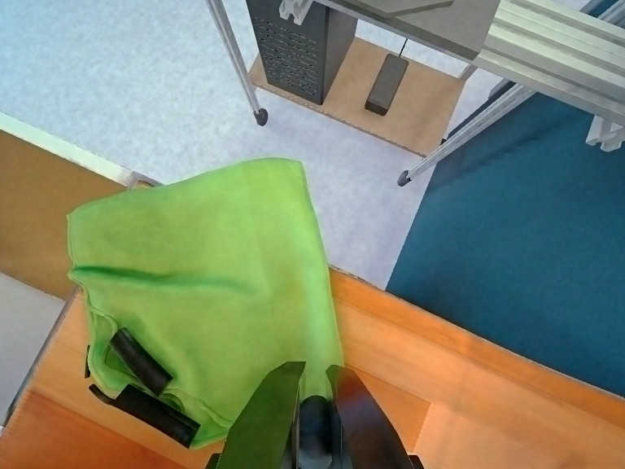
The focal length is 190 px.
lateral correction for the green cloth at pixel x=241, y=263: Left 0.041 m.
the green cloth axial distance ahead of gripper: 0.014 m.
